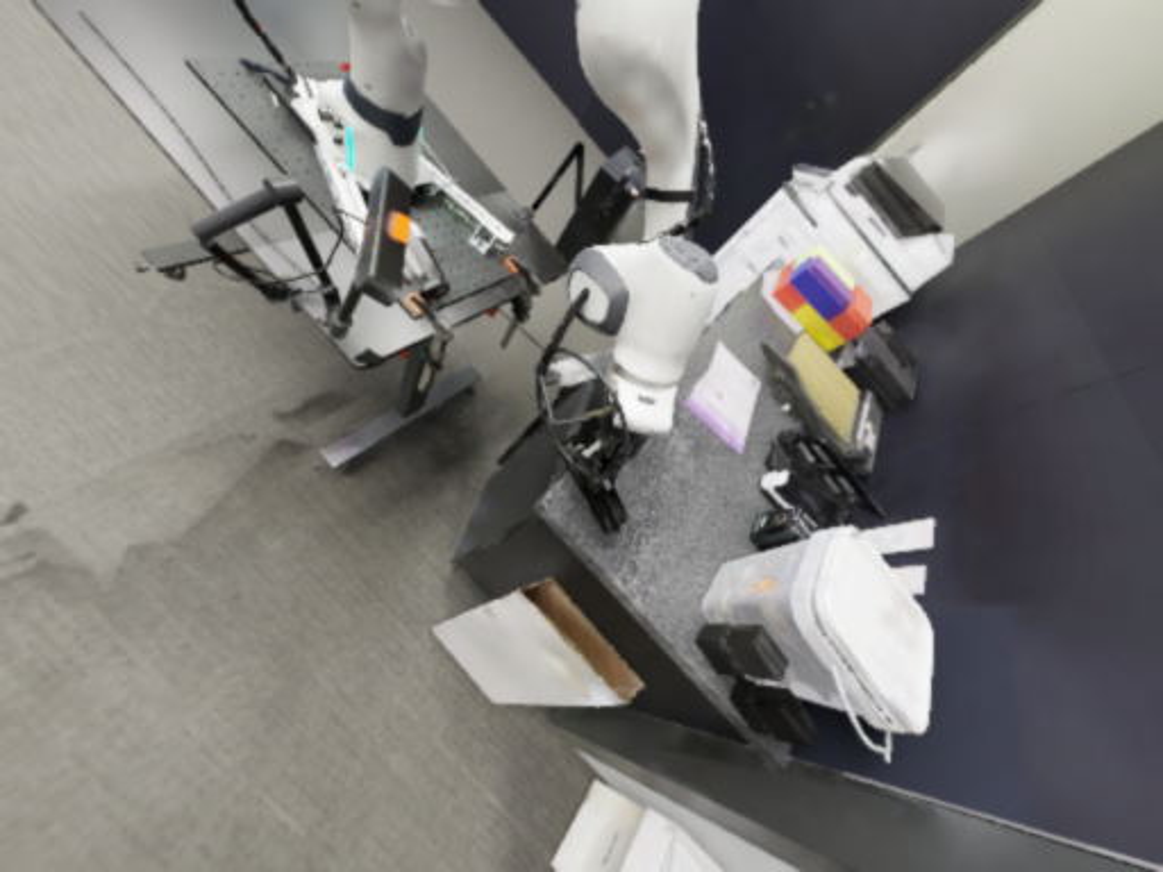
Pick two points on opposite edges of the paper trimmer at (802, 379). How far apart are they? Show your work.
Physical size ≈ 45.0 cm
Endpoints: (761, 341), (876, 449)
Size in pixels = sqrt((876 - 761)^2 + (449 - 341)^2) = 158 px
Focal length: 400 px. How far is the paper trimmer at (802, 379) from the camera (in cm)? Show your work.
Depth = focal length * physical size / size in pixels = 400 * 45.0 / 158 = 113.9 cm
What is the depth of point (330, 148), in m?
0.733
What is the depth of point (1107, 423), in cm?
74.8
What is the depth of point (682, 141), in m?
0.424
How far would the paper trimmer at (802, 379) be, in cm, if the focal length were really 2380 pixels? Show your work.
Depth = focal length * physical size / size in pixels = 2380 * 45.0 / 158 = 677.8 cm
